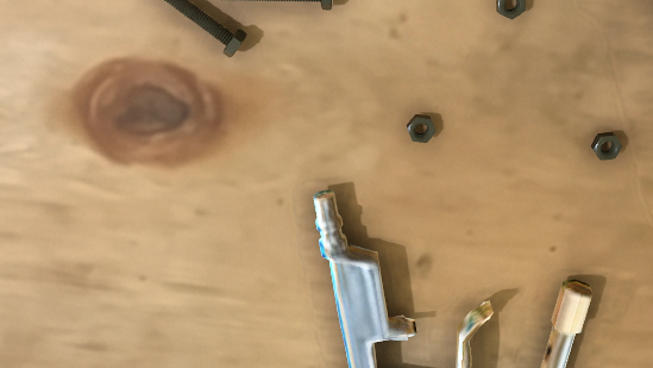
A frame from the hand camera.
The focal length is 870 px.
### Work out how far the hex nut near [500, 1] is from the camera's viewpoint.
About 31.6 centimeters.

### What's the distance from my viewpoint to the long metal rod near [576, 305]?
About 35.6 centimeters from the camera.

### What is the depth value of the small nut near [416, 122]?
33.4 centimeters.

